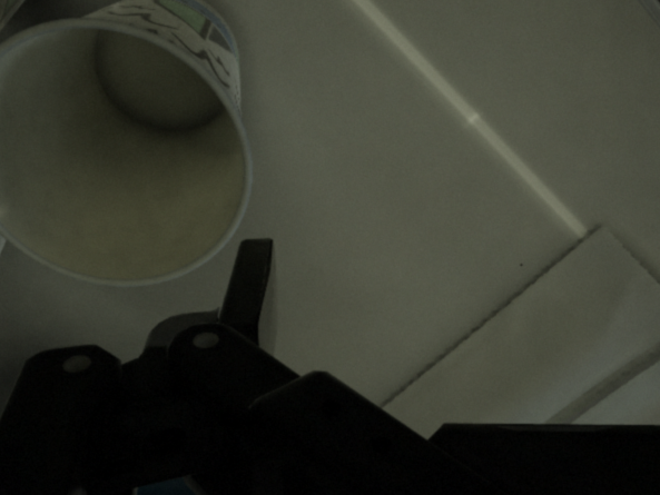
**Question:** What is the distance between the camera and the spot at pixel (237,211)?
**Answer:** Roughly 9.5 inches.

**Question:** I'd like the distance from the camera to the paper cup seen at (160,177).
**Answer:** Roughly 12.1 inches.

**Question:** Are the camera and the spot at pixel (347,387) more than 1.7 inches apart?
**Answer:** Yep.

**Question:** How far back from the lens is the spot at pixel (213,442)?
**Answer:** Roughly 4.7 inches.

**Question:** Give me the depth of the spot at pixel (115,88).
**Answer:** Roughly 12.9 inches.

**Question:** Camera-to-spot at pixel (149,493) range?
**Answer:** Roughly 18.1 inches.

